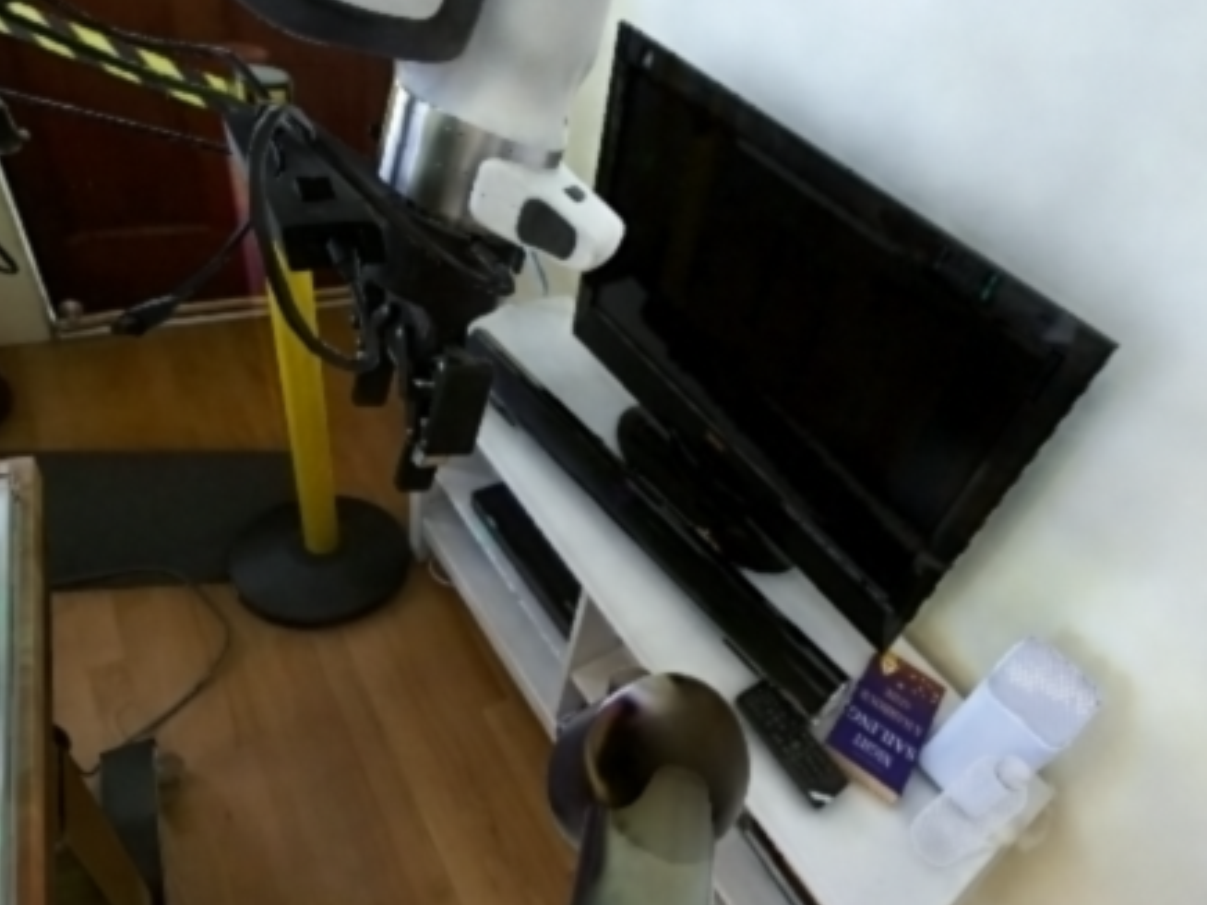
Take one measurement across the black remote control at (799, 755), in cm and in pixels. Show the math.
Physical size ≈ 15.7 cm
Edges: (747, 689), (832, 796)
Apparent size = sqrt((832 - 747)^2 + (796 - 689)^2) = 137 px
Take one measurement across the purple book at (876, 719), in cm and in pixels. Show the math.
Physical size ≈ 10.4 cm
Edges: (847, 703), (921, 744)
Apparent size = sqrt((921 - 847)^2 + (744 - 703)^2) = 85 px
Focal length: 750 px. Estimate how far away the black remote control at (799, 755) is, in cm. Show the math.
Distance = focal length * physical size / apparent size = 750 * 15.7 / 137 = 85.9 cm
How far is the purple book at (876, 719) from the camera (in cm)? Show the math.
Distance = focal length * physical size / apparent size = 750 * 10.4 / 85 = 91.8 cm
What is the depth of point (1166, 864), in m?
0.900
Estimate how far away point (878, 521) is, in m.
0.958
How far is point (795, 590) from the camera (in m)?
1.113
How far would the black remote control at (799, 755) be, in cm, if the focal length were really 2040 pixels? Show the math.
Distance = focal length * physical size / apparent size = 2040 * 15.7 / 137 = 233.8 cm
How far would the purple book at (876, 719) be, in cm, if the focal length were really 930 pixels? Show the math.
Distance = focal length * physical size / apparent size = 930 * 10.4 / 85 = 113.8 cm
